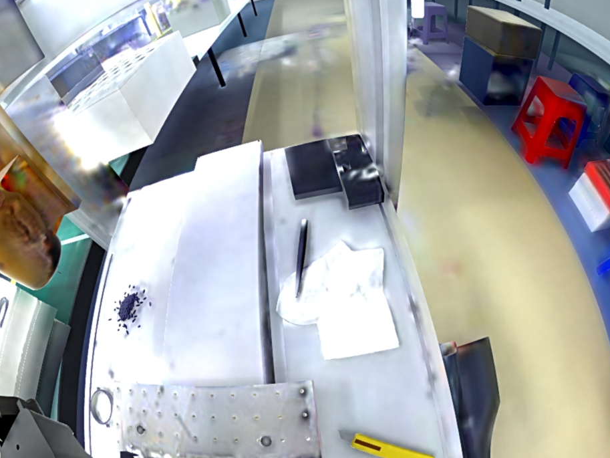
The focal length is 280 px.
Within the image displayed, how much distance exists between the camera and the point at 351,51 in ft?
0.969

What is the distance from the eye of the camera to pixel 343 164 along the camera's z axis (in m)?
0.351

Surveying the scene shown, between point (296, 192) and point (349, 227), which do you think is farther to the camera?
point (296, 192)

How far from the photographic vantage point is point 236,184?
0.366 meters

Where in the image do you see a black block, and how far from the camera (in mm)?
(348,164), 354 mm

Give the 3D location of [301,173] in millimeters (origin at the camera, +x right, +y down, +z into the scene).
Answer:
(-5, -75, 365)

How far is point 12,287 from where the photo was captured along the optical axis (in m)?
0.220

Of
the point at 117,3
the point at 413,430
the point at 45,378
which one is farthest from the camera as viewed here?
the point at 45,378

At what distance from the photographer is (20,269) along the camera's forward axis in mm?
139

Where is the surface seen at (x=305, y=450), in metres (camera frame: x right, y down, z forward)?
(-0.001, 0.163, 0.157)

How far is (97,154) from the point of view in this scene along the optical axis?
14.32 inches

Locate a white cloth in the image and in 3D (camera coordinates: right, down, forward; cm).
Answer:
(356,319), at (4.9, 8.7, 25.1)

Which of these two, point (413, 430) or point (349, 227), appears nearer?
point (413, 430)

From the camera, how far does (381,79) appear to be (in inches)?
9.41

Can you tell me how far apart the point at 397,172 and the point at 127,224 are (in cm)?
42.4

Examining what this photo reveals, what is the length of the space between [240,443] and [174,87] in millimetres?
758

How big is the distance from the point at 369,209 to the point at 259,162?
172mm

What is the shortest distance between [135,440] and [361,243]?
0.316 metres

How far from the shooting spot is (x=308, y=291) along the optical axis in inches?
10.93
